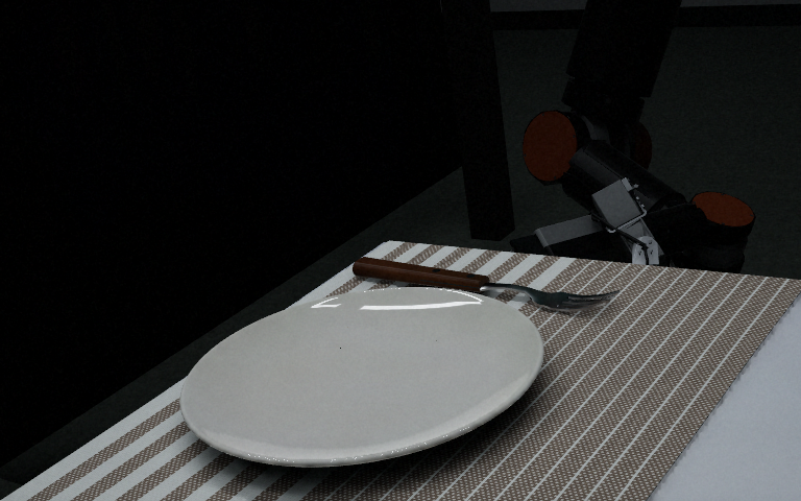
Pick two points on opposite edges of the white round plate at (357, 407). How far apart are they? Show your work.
True size: about 20.1 cm
Opposite edges: (181, 413), (542, 341)
Size in the image = sqrt((542 - 181)^2 + (413 - 341)^2) = 368 px
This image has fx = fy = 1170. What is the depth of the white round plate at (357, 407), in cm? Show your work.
Depth = focal length * true size / size in the image = 1170 * 20.1 / 368 = 63.9 cm
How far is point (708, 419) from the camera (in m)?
0.587
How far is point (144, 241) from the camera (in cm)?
199.3
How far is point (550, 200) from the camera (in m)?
2.977
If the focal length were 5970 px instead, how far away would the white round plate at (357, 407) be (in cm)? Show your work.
Depth = focal length * true size / size in the image = 5970 * 20.1 / 368 = 326.1 cm
